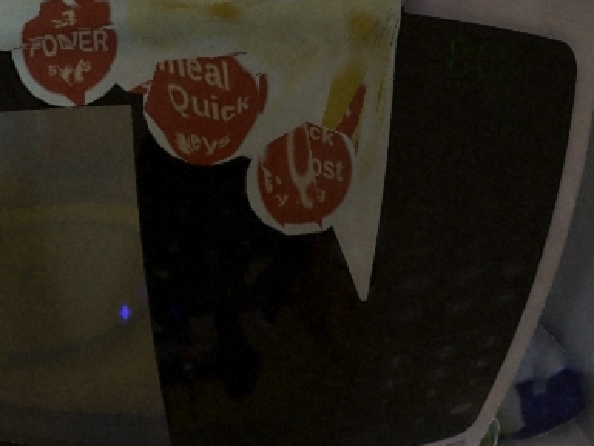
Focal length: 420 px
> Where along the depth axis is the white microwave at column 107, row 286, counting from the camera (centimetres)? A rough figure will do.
~12 centimeters
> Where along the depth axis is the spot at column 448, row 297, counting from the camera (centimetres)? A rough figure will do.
~15 centimeters
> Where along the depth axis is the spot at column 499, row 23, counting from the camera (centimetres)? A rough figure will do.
~11 centimeters
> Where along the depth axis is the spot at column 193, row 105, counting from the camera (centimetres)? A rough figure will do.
~10 centimeters
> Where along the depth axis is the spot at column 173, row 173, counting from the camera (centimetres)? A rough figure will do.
~11 centimeters
